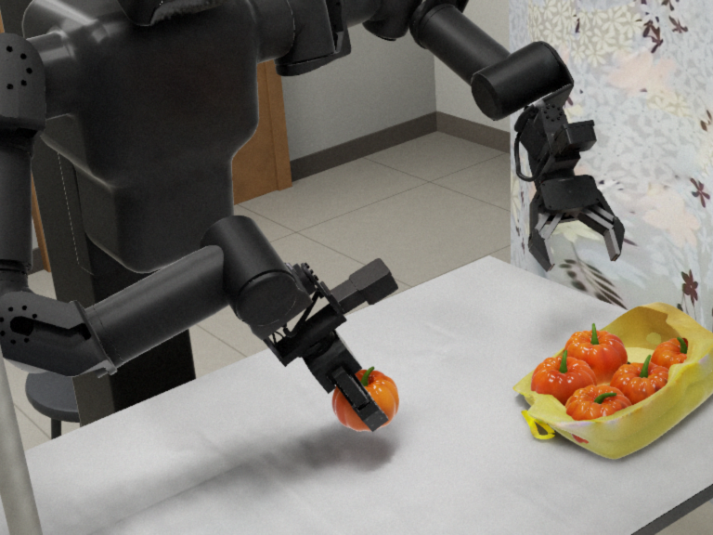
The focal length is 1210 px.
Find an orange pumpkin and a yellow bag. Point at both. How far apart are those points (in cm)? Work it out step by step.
Orange pumpkin: at (576, 406), depth ≈ 154.3 cm
Yellow bag: at (636, 435), depth ≈ 152.3 cm
Gap across the image ≈ 7.8 cm
Depth gap = 154.3 - 152.3 = 2.0 cm
Straight-line distance = sqrt(gap across the image^2 + depth gap^2) = sqrt(7.8^2 + 2.0^2) = 8.1 cm
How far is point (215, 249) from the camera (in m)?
1.387
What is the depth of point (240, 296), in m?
1.344
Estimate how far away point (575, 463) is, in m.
1.530
